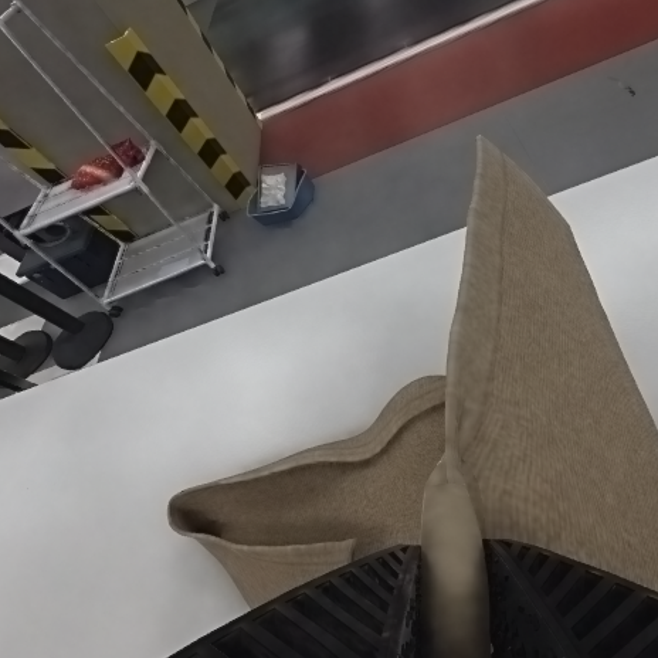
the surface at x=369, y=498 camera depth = 32.4 centimeters
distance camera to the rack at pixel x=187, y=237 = 188.2 centimeters
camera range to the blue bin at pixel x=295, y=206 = 196.8 centimeters
